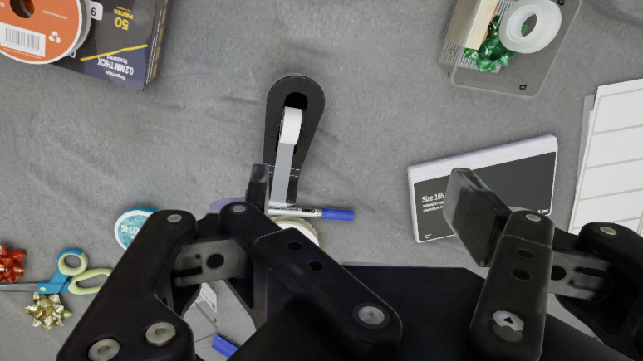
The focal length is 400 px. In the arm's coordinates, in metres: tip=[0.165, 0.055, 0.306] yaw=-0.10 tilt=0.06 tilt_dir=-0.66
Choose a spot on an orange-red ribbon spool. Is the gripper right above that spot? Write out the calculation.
Orange-red ribbon spool: at (24, 40)
Going straight down, the gripper lands at: (301, 51)
Error right in the picture: about -0.262 m
Error up in the picture: about 0.018 m
Picture right, in the arm's axes = (cos(yaw), sin(yaw)) = (cos(-0.10), sin(-0.10)) = (0.995, -0.100)
Picture up, in the arm's axes = (-sin(yaw), cos(yaw)) = (0.100, 0.995)
Move = error right * picture right + error up * picture up = -0.262 * (0.995, -0.100) + 0.018 * (0.100, 0.995) = (-0.259, 0.044) m
New position = tip + move = (0.165, 0.055) + (-0.259, 0.044) = (-0.094, 0.099) m
Distance to move = sqrt((-0.259)^2 + 0.044^2) = 0.263 m
Lined up (within 0.02 m)? 0.263 >= 0.02, so no
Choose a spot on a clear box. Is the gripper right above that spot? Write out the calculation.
Clear box: at (459, 69)
Going straight down, the gripper lands at: (301, 51)
Error right in the picture: about 0.185 m
Error up in the picture: about -0.013 m
Picture right, in the arm's axes = (cos(yaw), sin(yaw)) = (cos(-0.10), sin(-0.10)) = (0.995, -0.100)
Picture up, in the arm's axes = (-sin(yaw), cos(yaw)) = (0.100, 0.995)
Move = error right * picture right + error up * picture up = 0.185 * (0.995, -0.100) + (-0.013) * (0.100, 0.995) = (0.183, -0.031) m
New position = tip + move = (0.165, 0.055) + (0.183, -0.031) = (0.348, 0.024) m
Distance to move = sqrt(0.183^2 + (-0.031)^2) = 0.186 m
Lined up (within 0.02 m)? 0.186 >= 0.02, so no
